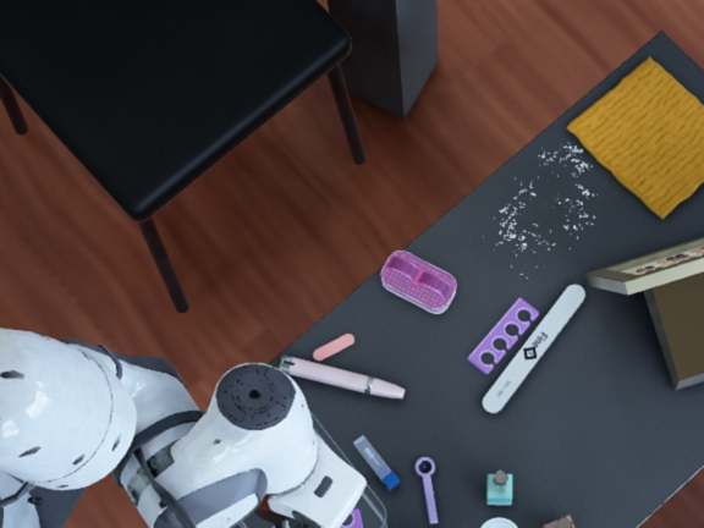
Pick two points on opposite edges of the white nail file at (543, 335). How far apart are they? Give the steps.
Real span ≈ 17.7 cm
Endpoints: (486, 411), (581, 286)
Span in the image = √((581 − 486)² + (411 − 286)²) = 157 px
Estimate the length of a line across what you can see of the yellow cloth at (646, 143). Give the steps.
Real span ≈ 13.5 cm
Endpoints: (615, 177), (692, 94)
Span in the image = √((692 − 615)² + (177 − 94)²) = 113 px
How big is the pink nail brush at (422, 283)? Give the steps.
Real span ≈ 8.4 cm
Endpoints: (385, 264), (452, 299)
Span in the image = √((452 − 385)² + (299 − 264)²) = 76 px
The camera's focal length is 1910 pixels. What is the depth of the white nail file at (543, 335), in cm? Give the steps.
Distance from the camera = focal length × real span ÷ span in the image = 1910 × 17.7 ÷ 157 = 215.3 cm
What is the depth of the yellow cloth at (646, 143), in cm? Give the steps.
Distance from the camera = focal length × real span ÷ span in the image = 1910 × 13.5 ÷ 113 = 228.2 cm
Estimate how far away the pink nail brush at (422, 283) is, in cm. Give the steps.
Distance from the camera = focal length × real span ÷ span in the image = 1910 × 8.4 ÷ 76 = 211.1 cm
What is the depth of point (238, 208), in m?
2.924
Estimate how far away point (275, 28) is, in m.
2.525
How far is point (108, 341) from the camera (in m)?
2.857
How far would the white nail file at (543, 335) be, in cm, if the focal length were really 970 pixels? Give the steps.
Distance from the camera = focal length × real span ÷ span in the image = 970 × 17.7 ÷ 157 = 109.4 cm
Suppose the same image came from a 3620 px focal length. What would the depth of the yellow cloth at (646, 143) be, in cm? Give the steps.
Distance from the camera = focal length × real span ÷ span in the image = 3620 × 13.5 ÷ 113 = 432.5 cm
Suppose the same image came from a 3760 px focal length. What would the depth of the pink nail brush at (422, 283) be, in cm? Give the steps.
Distance from the camera = focal length × real span ÷ span in the image = 3760 × 8.4 ÷ 76 = 415.6 cm
